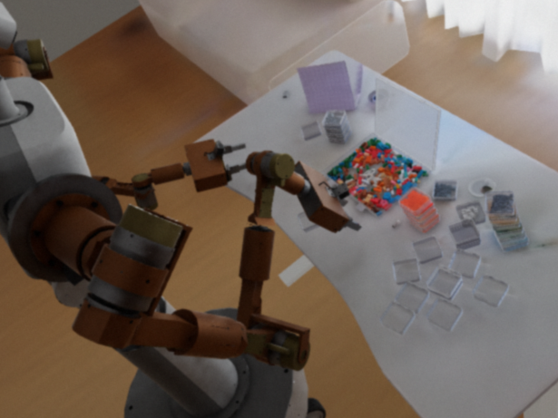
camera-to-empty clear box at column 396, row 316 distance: 1.09 meters
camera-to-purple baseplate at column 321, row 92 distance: 1.57 meters
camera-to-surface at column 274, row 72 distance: 2.53 meters
